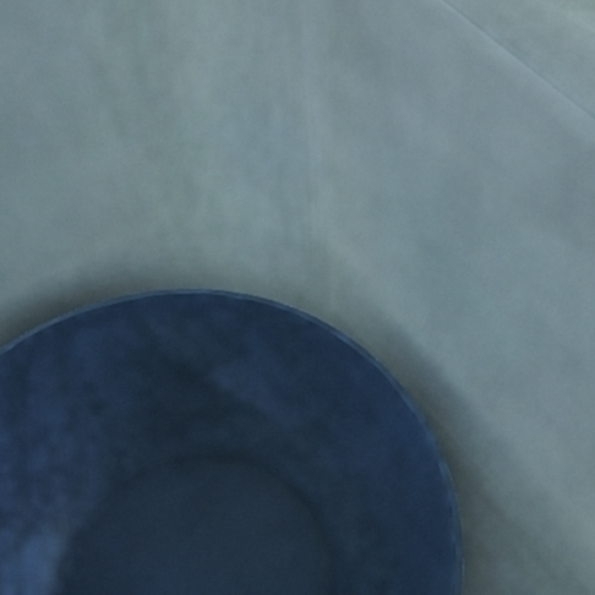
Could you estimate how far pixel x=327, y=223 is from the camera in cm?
25.9
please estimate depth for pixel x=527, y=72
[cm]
14.7
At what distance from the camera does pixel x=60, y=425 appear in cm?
27.3
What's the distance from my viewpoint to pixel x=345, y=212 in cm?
24.3
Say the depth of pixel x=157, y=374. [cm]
27.9
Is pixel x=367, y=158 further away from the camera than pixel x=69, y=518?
No
